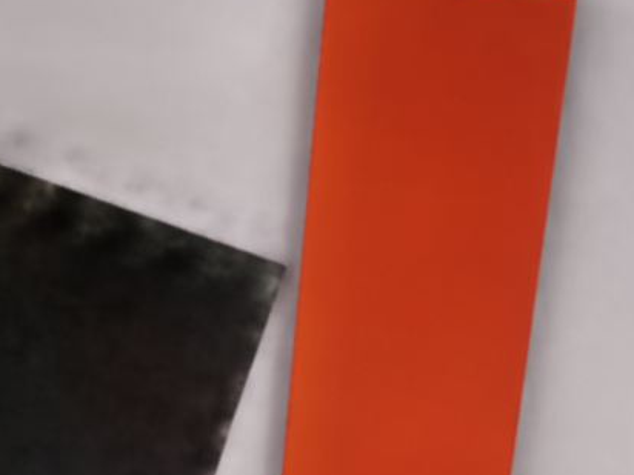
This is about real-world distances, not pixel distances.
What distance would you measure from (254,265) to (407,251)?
0.089 ft

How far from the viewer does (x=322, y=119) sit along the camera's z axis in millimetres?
159

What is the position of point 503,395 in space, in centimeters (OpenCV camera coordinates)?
(2.2, 1.8, 16.4)

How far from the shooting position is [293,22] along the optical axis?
17.4 centimetres

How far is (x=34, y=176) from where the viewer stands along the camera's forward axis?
0.602ft

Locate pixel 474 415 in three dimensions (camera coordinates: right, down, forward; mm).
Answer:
(19, 21, 165)

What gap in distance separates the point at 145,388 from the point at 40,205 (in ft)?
0.092

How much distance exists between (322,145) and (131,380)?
0.158ft

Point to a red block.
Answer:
[420,228]

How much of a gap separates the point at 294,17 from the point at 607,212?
0.045 meters

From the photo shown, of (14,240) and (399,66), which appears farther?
(14,240)

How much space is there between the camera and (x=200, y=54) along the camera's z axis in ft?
0.580

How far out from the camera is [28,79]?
0.181 m

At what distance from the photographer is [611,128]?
170 millimetres

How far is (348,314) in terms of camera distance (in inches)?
6.47

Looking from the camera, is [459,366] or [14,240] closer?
[459,366]

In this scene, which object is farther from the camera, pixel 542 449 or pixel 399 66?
pixel 542 449

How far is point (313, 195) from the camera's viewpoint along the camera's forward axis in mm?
162
